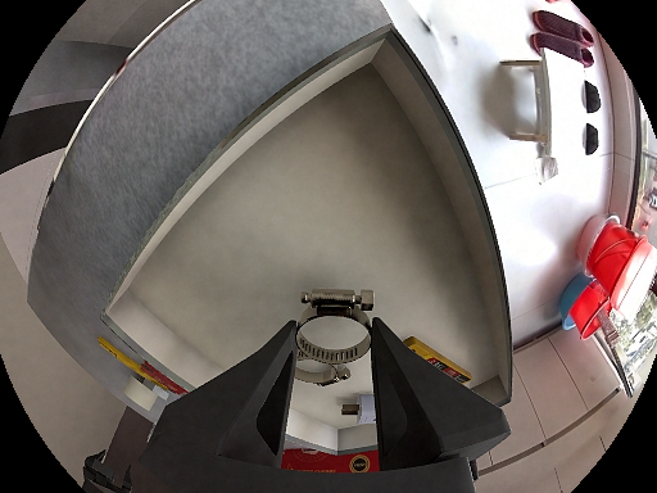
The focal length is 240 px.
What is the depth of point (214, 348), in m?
0.160
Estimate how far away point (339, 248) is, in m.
0.112
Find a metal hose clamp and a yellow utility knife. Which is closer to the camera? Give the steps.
Metal hose clamp: pixel (325, 297), depth ≈ 9.3 cm
Yellow utility knife: pixel (123, 358), depth ≈ 19.4 cm
Depths: 9.3 < 19.4
Answer: metal hose clamp
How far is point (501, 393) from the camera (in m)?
0.166
